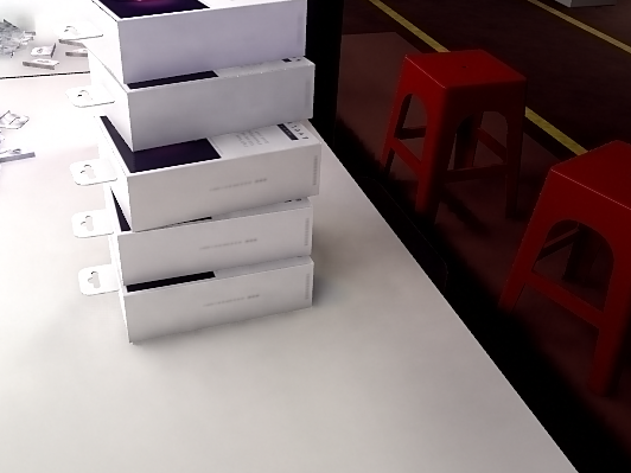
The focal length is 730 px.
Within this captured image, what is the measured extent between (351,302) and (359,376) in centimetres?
9.4

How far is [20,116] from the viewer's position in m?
0.958

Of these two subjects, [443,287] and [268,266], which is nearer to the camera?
[268,266]

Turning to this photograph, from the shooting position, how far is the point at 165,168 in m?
0.552

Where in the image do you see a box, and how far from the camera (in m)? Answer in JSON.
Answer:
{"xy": [211, 178], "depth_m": 0.572}

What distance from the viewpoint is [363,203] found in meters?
0.816

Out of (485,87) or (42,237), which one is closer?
(42,237)

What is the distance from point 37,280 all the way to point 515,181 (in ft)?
5.917

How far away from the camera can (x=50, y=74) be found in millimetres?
1093

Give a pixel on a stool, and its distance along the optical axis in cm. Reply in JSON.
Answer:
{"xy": [464, 100], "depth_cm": 203.4}

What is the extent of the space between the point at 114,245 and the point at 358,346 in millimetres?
230

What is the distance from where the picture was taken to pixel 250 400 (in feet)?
1.837

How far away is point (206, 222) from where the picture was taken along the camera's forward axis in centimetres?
58.5

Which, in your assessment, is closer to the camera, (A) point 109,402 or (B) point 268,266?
(A) point 109,402

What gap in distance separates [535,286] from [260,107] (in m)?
1.276

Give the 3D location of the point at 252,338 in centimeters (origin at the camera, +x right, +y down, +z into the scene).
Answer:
(-5.4, 8.7, 61.9)

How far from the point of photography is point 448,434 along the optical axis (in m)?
0.540

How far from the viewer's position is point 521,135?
216.1 cm

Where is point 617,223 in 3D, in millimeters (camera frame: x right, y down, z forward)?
(633, -27, 1517)
